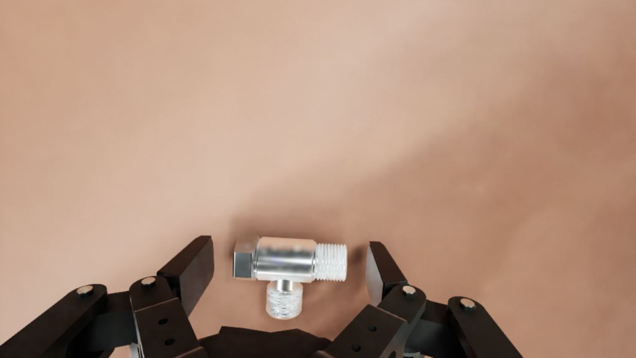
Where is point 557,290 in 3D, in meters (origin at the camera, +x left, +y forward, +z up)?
(-0.137, 0.173, -0.064)

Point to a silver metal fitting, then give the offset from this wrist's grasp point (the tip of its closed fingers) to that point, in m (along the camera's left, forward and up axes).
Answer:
(294, 262), offset (-0.003, -0.017, -0.003)

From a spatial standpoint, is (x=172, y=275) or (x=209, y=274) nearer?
(x=172, y=275)

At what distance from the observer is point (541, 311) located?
6.87 inches

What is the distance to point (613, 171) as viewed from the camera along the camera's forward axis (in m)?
0.167

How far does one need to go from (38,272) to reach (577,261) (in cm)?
30.6

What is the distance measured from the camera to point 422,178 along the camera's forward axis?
0.167 meters

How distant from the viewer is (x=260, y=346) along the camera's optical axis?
0.085 metres

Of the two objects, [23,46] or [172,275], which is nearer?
[172,275]

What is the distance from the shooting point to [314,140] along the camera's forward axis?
165 mm

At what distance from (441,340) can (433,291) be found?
0.244 ft

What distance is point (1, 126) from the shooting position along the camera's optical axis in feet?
0.536

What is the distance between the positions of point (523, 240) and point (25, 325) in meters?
0.289

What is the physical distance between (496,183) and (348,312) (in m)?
0.111

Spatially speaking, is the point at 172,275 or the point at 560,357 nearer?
the point at 172,275

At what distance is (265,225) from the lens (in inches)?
6.65

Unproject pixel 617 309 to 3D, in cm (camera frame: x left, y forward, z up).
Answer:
(-17.3, 17.4, -7.6)

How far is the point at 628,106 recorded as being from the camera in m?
0.163
